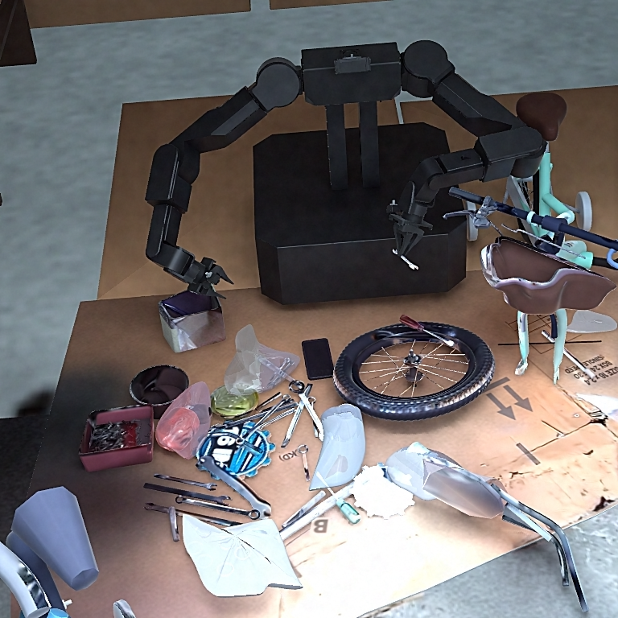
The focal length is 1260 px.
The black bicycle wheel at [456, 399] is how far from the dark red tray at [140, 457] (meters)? Close to 0.83 meters.
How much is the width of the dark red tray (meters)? 0.19 meters, roughly.
